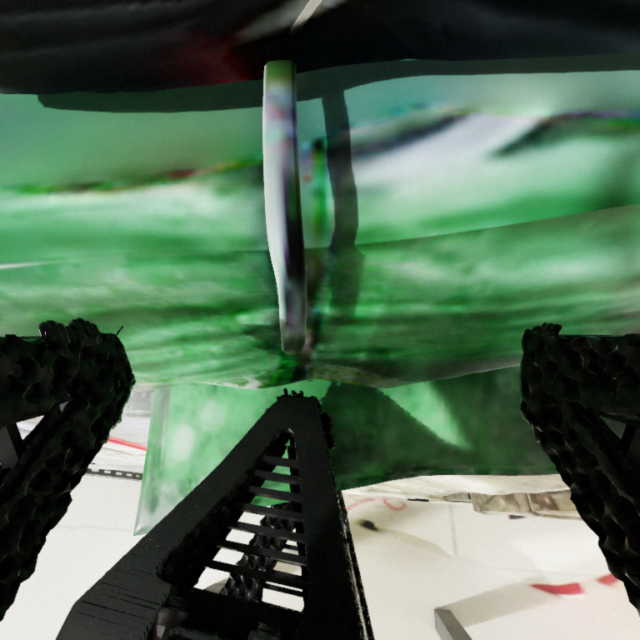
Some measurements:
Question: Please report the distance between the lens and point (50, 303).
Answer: 3.0 inches.

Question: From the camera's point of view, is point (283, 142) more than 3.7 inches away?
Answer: No.

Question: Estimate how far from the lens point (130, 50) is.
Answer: 2.6 inches.

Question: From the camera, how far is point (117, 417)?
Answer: 2.9 inches.

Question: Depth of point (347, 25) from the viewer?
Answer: 2.4 inches.

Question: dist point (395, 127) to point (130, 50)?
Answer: 2.2 inches.

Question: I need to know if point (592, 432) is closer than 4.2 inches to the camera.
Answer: Yes.

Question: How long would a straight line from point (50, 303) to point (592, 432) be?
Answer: 4.5 inches.

